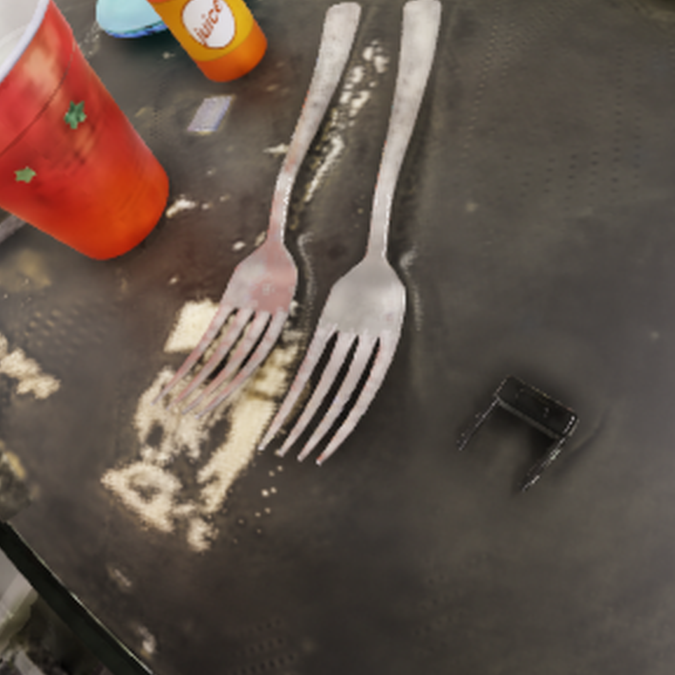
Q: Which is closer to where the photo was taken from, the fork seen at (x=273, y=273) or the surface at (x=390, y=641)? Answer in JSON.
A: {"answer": "surface at (x=390, y=641)"}
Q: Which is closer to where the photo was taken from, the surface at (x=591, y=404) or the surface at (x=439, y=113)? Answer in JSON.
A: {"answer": "surface at (x=591, y=404)"}
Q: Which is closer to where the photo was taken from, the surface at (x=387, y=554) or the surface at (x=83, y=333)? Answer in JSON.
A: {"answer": "surface at (x=387, y=554)"}
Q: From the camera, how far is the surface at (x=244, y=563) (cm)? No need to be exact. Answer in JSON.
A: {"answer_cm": 17}
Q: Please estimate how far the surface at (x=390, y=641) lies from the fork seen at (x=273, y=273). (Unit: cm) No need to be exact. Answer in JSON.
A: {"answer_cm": 12}
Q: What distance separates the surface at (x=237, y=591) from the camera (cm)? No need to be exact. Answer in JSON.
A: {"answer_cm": 17}
